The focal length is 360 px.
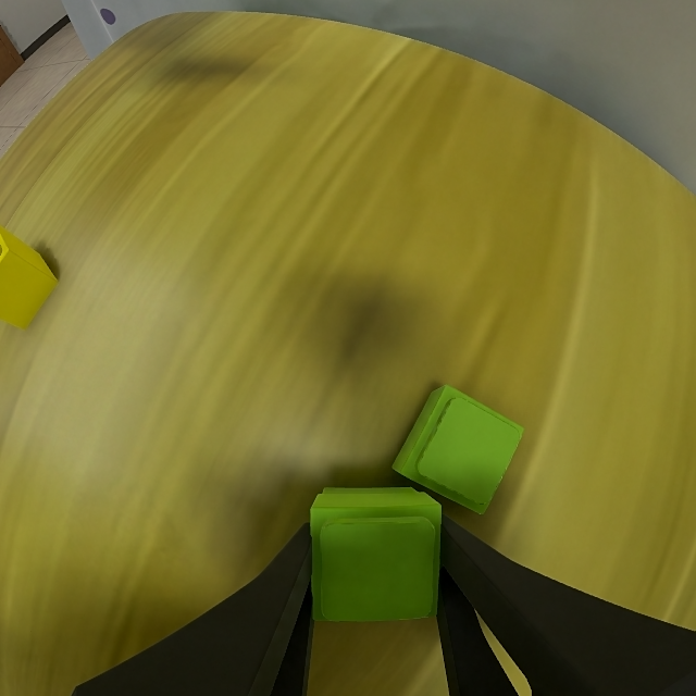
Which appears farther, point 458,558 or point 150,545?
point 150,545

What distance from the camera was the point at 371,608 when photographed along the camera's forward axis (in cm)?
7.0

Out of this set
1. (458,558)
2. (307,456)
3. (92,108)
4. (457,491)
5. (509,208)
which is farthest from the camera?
(92,108)

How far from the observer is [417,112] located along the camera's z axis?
164 millimetres

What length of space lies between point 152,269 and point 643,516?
25.1 cm

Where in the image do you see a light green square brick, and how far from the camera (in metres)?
(350, 569), 0.072 metres

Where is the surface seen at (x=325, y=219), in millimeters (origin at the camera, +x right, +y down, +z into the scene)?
(-9, -54, 146)

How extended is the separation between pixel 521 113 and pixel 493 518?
0.22 metres

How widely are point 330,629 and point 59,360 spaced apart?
0.16m

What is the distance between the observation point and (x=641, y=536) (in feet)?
0.37

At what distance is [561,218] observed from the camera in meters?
0.15

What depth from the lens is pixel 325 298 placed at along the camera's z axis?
0.451 feet

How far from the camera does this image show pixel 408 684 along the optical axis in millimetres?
100

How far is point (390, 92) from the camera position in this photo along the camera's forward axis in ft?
0.55

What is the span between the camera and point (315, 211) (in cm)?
14.7

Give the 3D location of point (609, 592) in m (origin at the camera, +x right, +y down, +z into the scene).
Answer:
(0.120, 0.112, 0.108)

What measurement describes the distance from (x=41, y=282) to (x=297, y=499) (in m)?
0.15

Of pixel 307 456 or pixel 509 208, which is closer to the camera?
pixel 307 456
